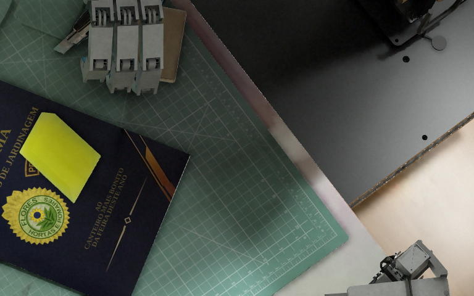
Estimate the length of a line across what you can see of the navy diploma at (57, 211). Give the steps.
Physical size ≈ 22.0 cm
Endpoints: (34, 273), (95, 117)
Size in the image = √((95 - 34)² + (273 - 117)²) = 168 px
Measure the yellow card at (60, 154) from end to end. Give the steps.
Physical size ≈ 10.0 cm
Endpoints: (32, 129), (87, 179)
Size in the image = √((87 - 32)² + (179 - 129)²) = 74 px
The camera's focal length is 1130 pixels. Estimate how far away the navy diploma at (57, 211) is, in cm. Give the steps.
Distance from the camera = focal length × physical size / size in the image = 1130 × 22.0 / 168 = 148.0 cm
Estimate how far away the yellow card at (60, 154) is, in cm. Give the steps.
Distance from the camera = focal length × physical size / size in the image = 1130 × 10.0 / 74 = 152.7 cm
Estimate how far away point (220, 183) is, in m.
1.49
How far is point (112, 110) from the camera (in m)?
1.51
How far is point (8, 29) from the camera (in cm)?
152.7
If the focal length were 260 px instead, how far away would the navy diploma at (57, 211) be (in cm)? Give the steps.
Distance from the camera = focal length × physical size / size in the image = 260 × 22.0 / 168 = 34.0 cm
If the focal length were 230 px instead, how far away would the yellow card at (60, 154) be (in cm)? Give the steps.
Distance from the camera = focal length × physical size / size in the image = 230 × 10.0 / 74 = 31.1 cm
